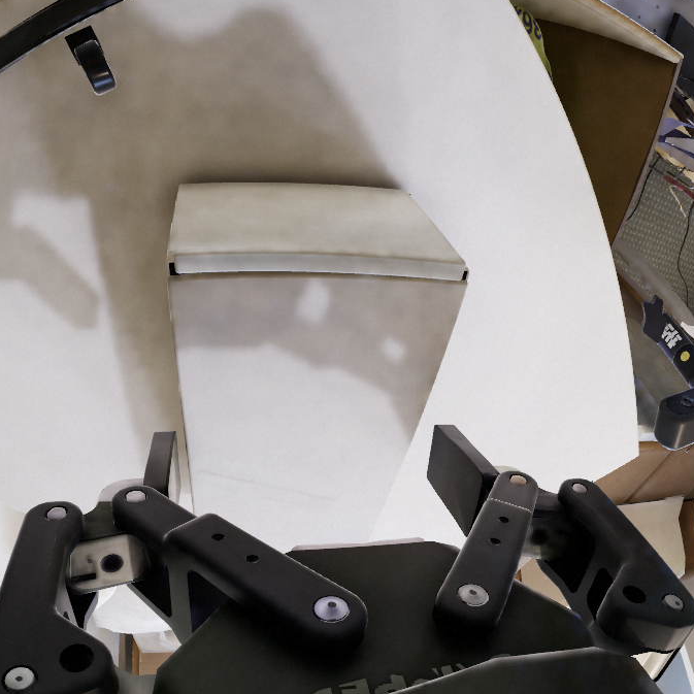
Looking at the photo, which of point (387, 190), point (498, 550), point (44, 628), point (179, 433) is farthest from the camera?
point (179, 433)

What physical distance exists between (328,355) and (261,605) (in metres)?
0.075

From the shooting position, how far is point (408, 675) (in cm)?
6.4

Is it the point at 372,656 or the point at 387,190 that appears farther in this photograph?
the point at 387,190

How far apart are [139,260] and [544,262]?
15.7 centimetres

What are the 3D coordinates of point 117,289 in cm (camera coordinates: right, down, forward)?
(-7.9, -2.3, 16.2)

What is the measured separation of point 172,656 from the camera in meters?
0.064

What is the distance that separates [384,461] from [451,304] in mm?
65

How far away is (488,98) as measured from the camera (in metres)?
0.150

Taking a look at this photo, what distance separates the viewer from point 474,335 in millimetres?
215

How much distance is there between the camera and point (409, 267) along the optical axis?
0.404 ft

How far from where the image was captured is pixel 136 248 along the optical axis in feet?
0.507

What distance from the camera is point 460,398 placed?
0.783 feet

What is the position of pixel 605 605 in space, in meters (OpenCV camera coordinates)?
(0.057, 0.048, 0.084)

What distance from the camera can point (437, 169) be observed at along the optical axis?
0.535ft

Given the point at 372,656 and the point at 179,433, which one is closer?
the point at 372,656

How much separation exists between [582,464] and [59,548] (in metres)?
0.319

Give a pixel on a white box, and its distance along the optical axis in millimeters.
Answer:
(312, 333), 129 millimeters
